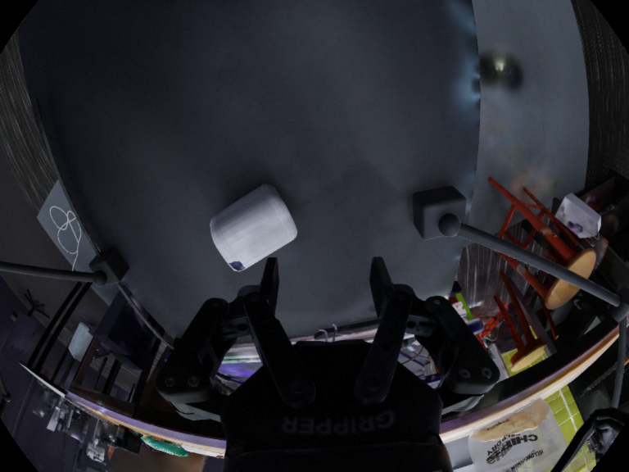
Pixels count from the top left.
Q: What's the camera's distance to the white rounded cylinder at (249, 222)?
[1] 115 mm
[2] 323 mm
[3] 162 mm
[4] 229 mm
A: 4
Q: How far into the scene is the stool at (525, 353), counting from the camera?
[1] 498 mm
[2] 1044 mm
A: 2
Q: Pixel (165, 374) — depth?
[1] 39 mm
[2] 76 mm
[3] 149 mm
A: 2
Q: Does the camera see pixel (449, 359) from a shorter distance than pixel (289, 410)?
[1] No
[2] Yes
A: 1
